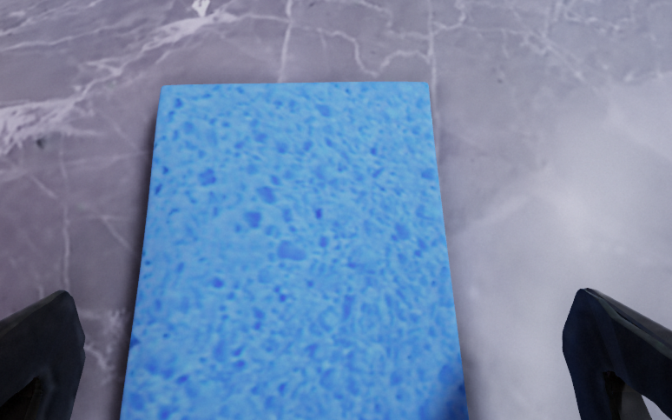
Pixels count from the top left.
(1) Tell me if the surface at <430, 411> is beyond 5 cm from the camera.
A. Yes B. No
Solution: A
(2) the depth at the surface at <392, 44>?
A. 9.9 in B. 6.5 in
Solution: B
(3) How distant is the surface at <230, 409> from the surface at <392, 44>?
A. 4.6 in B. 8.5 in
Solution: A
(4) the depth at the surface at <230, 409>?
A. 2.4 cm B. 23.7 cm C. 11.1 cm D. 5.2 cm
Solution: C
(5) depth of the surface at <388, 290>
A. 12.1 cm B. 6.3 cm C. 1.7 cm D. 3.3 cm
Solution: A
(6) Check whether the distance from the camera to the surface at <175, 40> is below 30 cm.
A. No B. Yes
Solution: B
